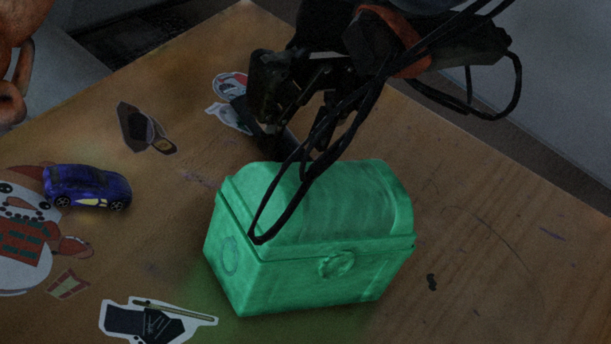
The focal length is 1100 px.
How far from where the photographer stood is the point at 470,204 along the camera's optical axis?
1022mm

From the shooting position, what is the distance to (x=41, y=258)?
77.0cm

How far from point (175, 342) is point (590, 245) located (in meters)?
0.463

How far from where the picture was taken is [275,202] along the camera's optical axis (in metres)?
0.757

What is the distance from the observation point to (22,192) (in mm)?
815

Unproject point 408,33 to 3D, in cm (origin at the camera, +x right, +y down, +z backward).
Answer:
(7.5, -10.2, -80.3)

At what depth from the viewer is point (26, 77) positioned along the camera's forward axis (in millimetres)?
1666

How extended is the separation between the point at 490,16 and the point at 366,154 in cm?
36.2

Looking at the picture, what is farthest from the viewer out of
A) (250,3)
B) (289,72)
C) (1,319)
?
(250,3)

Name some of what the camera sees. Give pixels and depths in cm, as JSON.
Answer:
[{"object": "blue toy car", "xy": [83, 190], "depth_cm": 81.6}]

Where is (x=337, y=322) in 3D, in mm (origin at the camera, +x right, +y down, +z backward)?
(24, 114, -828)

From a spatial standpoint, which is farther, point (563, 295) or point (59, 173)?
point (563, 295)

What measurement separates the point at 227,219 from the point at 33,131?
19.2cm

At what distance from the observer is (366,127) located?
1.061 meters

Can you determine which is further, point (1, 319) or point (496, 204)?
point (496, 204)

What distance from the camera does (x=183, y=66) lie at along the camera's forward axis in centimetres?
102.8

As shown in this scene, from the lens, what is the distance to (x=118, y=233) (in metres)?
0.818

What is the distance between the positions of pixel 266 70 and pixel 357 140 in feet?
0.642
